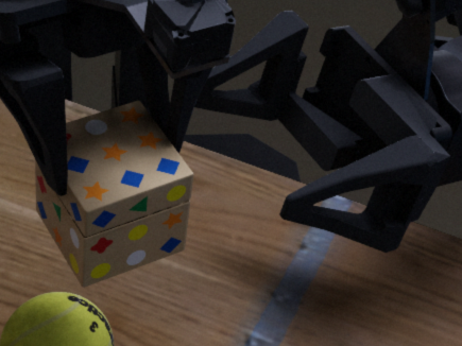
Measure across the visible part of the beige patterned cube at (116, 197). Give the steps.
Actual span ≈ 7.6 cm
Edges: (86, 116), (142, 266)
Span in pixels = sqrt((142 - 86)^2 + (266 - 116)^2) = 160 px
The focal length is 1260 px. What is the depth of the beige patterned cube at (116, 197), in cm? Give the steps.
Distance = focal length * actual span / span in pixels = 1260 * 7.6 / 160 = 59.9 cm
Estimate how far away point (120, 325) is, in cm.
78.1
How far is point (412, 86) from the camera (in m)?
0.692
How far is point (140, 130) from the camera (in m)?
0.593
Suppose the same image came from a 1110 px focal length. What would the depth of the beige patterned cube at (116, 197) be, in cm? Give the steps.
Distance = focal length * actual span / span in pixels = 1110 * 7.6 / 160 = 52.7 cm
